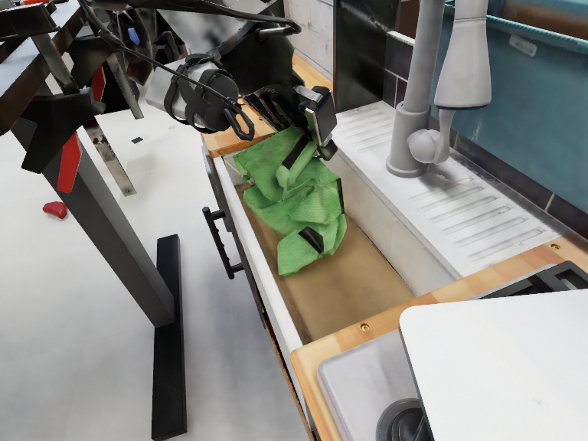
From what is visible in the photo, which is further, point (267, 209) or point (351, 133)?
point (351, 133)

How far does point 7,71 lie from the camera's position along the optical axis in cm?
35.8

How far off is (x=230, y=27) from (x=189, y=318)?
84.7cm

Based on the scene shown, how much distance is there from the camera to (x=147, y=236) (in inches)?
48.82

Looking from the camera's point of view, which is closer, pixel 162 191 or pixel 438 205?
pixel 438 205

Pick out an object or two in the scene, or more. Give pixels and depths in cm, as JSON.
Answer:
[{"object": "faucet handle", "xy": [439, 142], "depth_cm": 34.0}, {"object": "green towel", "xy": [289, 176], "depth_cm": 38.3}]

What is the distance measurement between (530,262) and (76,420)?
96.7cm

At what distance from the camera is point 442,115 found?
32.0 cm

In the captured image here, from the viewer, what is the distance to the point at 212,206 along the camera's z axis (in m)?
1.32

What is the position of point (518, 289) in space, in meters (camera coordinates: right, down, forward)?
(0.165, 0.050, 0.257)

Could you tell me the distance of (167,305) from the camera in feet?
2.94

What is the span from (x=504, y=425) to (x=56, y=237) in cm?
148.0

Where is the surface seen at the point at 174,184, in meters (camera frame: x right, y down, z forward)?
(-0.495, -0.147, 1.450)

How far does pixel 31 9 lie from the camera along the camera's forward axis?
0.36 m

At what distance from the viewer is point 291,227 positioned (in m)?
0.43

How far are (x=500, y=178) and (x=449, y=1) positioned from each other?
186 millimetres

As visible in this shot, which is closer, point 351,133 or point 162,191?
point 351,133

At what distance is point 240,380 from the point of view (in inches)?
32.91
